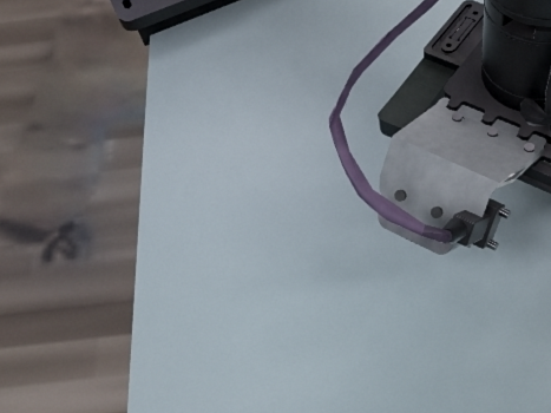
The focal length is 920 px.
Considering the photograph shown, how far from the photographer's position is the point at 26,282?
1499 mm

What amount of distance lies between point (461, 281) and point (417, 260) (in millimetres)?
31

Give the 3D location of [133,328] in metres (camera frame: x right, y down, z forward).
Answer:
(-0.084, 0.073, 0.560)

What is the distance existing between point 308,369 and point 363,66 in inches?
8.16

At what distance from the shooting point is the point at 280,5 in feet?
2.23

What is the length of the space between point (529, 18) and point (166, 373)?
0.945 feet

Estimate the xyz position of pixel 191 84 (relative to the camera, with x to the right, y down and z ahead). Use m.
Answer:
(-0.057, -0.085, 0.655)

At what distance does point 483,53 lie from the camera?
0.45m

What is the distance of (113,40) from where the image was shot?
1.75 m

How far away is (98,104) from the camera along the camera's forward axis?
1671 mm

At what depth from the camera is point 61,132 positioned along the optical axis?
1.65m

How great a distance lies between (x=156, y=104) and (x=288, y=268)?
0.544ft

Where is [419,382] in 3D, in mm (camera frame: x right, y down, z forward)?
(81, 99, 506)

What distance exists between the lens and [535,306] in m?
0.52

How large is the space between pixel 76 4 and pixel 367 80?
4.262 ft

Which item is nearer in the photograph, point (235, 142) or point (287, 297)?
point (287, 297)

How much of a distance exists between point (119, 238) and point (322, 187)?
965 mm

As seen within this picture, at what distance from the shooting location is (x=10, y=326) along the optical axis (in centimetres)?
146.2

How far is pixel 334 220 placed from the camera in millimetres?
574
